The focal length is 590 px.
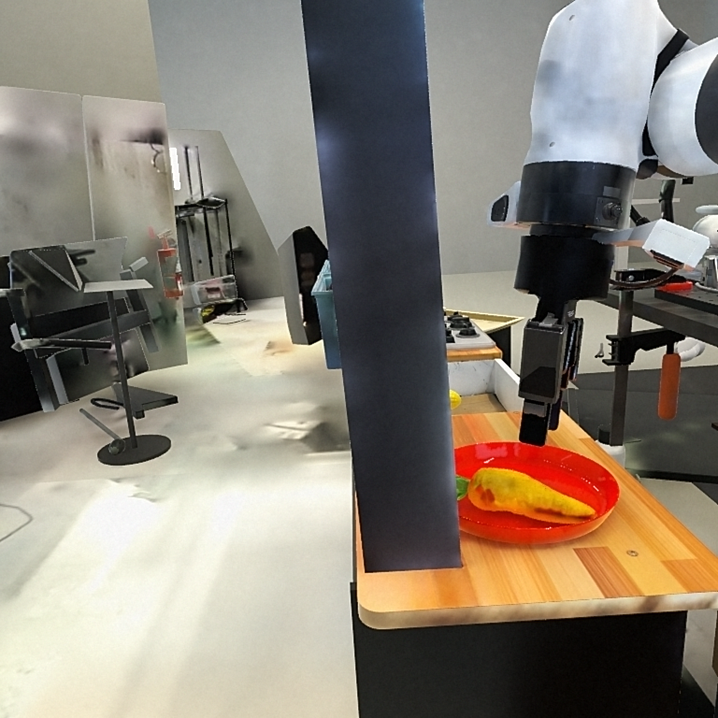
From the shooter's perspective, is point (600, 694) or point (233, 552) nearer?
point (600, 694)

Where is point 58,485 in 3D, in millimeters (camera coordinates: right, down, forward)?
(-996, 420, 1968)

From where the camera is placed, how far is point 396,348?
42.7 cm

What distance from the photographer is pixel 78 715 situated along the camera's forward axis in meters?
1.06

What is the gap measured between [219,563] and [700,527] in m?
1.22

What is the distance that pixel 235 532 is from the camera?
63.72 inches

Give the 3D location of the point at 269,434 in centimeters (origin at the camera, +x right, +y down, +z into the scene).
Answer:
(-34.4, 29.0, 228.9)

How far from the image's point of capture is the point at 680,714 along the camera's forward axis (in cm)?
94.8

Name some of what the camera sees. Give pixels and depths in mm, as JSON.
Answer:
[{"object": "orange carrot toy", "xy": [540, 504], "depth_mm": 514}]

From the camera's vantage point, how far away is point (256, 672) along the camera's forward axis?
1130 mm

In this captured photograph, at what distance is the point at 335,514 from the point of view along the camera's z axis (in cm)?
167.6

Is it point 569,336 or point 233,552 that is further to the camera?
point 233,552

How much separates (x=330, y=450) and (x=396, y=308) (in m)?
1.73

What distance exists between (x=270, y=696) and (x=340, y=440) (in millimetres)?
1157

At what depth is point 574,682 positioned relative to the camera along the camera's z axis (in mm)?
502

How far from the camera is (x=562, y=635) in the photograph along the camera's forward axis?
490 millimetres

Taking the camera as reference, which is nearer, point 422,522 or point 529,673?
point 422,522

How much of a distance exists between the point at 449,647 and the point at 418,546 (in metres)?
0.10
